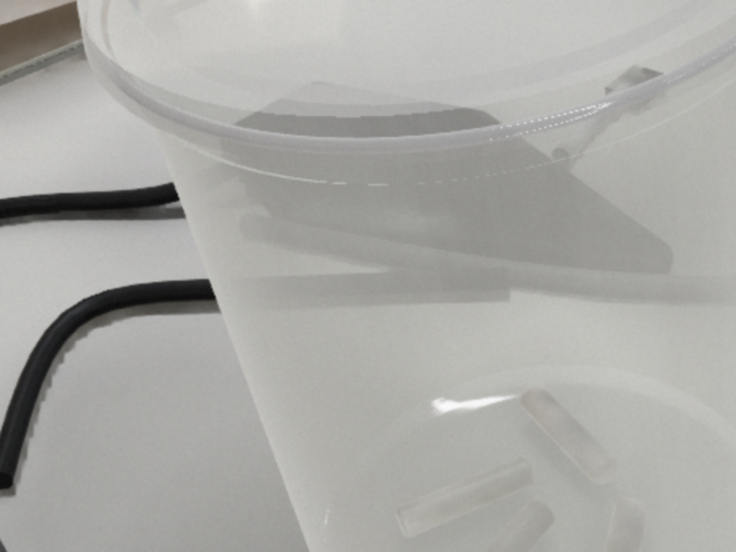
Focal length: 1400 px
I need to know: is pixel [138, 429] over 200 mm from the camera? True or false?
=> True
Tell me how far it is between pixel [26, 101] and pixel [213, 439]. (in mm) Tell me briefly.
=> Just about 190 mm.
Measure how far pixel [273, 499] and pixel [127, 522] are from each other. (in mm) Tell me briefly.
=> Just about 33 mm.
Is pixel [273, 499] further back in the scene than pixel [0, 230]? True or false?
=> False
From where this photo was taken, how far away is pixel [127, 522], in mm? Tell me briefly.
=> It's roughly 317 mm from the lens.
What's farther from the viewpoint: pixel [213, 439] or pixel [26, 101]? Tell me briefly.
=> The more distant is pixel [26, 101].
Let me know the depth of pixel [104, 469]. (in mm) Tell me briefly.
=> Roughly 332 mm.
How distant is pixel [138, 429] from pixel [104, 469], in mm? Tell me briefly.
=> 14 mm
